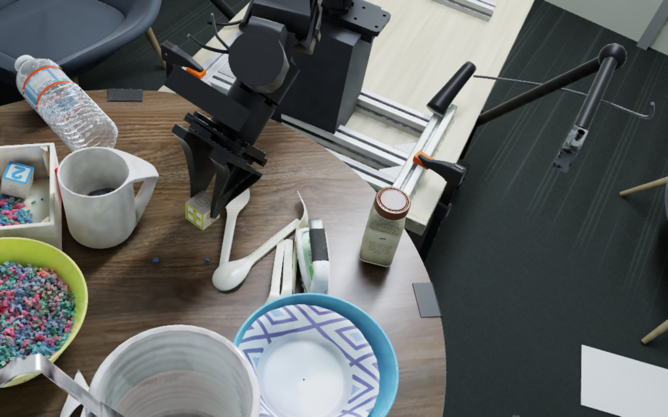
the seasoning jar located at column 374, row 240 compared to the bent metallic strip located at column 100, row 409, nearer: The bent metallic strip.
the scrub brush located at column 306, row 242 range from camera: 85.7 centimetres.
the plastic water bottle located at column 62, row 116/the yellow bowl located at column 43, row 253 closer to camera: The yellow bowl.
